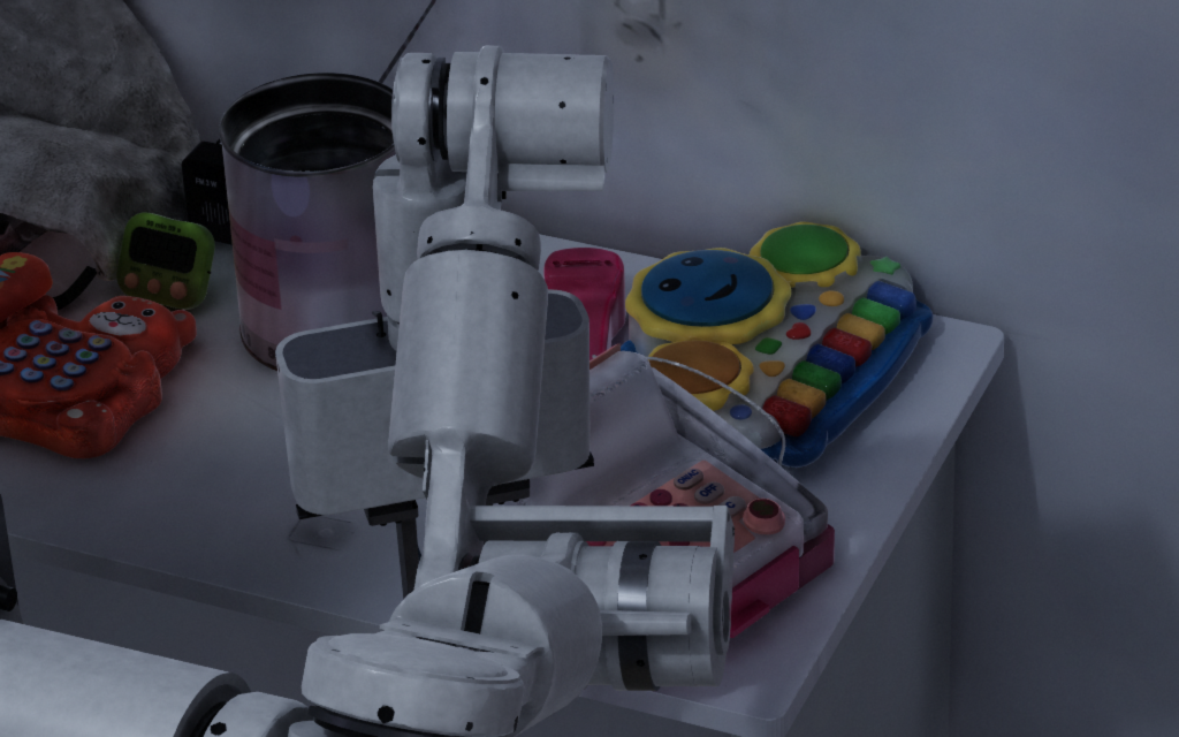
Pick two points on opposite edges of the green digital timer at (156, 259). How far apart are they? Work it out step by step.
Real size ≈ 6.7 cm
Endpoints: (121, 252), (210, 270)
Size in pixels = sqrt((210 - 121)^2 + (270 - 252)^2) = 91 px
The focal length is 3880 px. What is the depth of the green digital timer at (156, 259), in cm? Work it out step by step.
Depth = focal length * real size / size in pixels = 3880 * 6.7 / 91 = 285.7 cm
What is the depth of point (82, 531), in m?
2.502
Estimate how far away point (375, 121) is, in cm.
263.4
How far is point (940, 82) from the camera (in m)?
2.570
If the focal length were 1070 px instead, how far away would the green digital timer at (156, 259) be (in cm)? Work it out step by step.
Depth = focal length * real size / size in pixels = 1070 * 6.7 / 91 = 78.8 cm
